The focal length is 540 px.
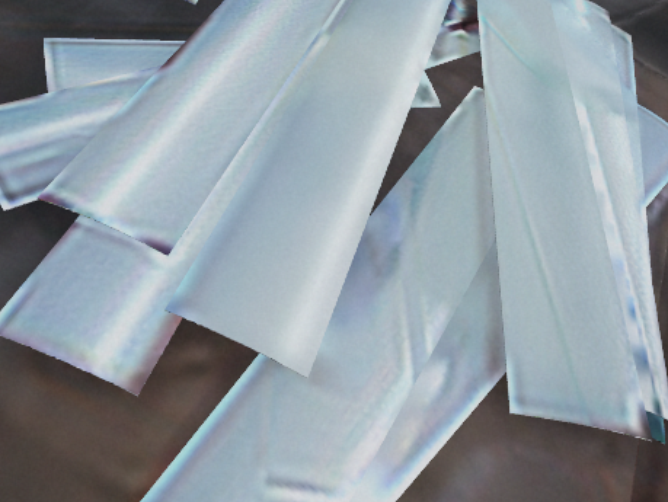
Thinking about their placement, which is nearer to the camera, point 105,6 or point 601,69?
point 105,6

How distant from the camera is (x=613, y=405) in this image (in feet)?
0.293

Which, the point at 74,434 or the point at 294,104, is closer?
the point at 74,434

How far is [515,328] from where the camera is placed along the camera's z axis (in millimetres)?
96

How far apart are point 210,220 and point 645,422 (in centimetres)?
8.0

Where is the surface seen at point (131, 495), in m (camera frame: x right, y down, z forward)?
(-0.027, 0.033, 0.069)

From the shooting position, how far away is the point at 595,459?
0.091 meters

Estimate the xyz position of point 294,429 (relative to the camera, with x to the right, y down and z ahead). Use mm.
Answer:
(-6, 26, 76)

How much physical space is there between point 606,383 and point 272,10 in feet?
0.347

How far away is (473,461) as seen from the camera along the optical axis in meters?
0.085

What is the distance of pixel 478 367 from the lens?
0.094 meters

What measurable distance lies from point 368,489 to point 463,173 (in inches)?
2.78

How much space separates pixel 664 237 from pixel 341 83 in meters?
0.084

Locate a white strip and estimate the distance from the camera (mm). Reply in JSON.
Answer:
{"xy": [230, 288], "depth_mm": 84}

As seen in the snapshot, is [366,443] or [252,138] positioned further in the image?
[252,138]

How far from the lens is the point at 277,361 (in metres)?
0.080

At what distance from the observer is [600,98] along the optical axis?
14.9 cm

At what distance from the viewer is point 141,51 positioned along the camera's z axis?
11.7 cm
